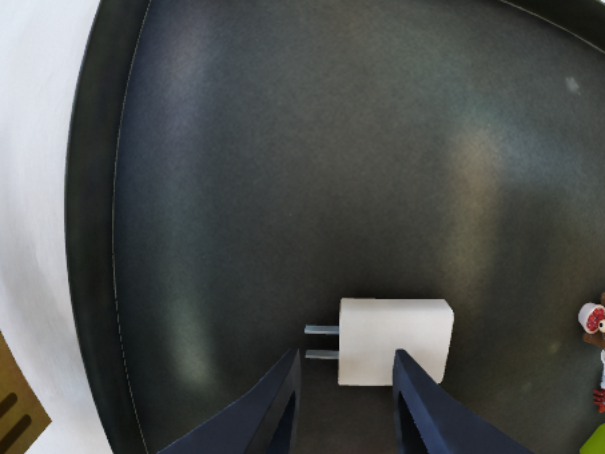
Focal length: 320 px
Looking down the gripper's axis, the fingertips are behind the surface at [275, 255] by 0.033 metres.
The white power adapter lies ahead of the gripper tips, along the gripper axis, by 0.008 metres.
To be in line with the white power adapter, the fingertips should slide 0.008 metres right.
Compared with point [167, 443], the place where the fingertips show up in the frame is higher.
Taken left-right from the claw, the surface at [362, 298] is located 0.006 metres right.
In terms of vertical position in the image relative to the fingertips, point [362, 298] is further up.
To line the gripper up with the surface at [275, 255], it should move 0.029 metres left and 0.026 metres up.
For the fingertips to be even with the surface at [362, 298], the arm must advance 0.030 metres.
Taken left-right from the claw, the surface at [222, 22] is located 0.054 metres left.
